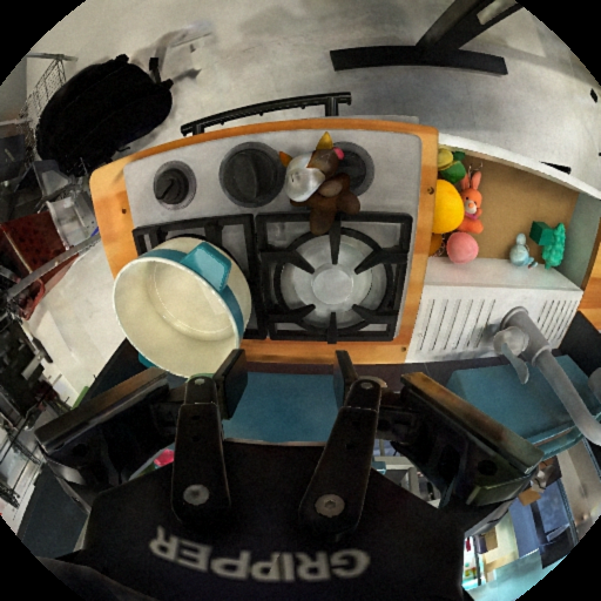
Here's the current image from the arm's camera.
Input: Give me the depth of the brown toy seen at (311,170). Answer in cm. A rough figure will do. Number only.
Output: 15
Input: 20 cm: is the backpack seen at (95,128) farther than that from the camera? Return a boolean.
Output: True
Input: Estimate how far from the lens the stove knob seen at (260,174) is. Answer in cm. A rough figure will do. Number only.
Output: 19
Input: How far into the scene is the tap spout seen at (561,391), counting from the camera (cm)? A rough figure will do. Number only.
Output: 15
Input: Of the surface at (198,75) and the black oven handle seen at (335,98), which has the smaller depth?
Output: black oven handle seen at (335,98)
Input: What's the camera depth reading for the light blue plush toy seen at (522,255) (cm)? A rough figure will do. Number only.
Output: 29
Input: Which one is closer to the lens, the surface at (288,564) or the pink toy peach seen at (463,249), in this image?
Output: surface at (288,564)
